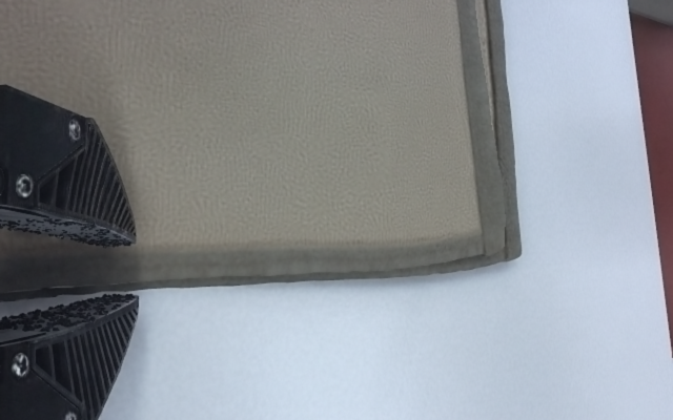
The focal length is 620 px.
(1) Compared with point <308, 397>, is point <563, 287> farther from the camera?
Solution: yes
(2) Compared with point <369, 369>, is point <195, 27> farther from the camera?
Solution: no
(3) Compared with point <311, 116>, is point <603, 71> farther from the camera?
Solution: yes
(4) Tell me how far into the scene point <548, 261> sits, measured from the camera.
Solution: approx. 36.5 centimetres
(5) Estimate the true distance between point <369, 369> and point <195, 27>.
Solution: approx. 15.8 centimetres
